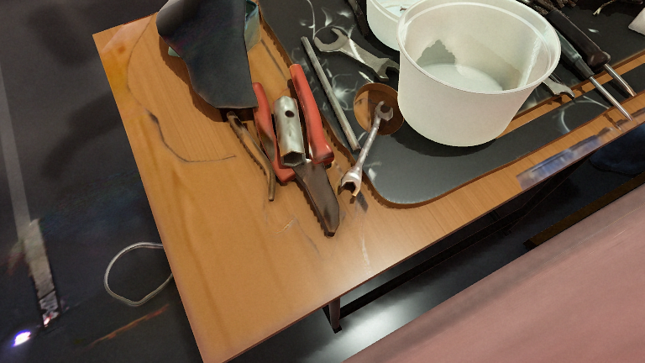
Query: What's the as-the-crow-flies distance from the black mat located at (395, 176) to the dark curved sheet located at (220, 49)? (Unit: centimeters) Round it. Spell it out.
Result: Twenty-five centimetres
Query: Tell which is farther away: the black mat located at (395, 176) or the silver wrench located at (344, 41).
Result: The silver wrench
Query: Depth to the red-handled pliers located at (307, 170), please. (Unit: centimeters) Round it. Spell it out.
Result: Forty centimetres
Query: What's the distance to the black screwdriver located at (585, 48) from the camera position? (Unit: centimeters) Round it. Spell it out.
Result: Forty-six centimetres
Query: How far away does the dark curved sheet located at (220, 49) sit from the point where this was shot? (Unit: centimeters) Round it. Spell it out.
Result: Forty-four centimetres
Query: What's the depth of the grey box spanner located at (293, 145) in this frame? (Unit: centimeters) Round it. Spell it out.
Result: Thirty-nine centimetres
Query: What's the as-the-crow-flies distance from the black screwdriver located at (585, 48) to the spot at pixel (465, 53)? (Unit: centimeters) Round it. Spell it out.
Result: Fifteen centimetres
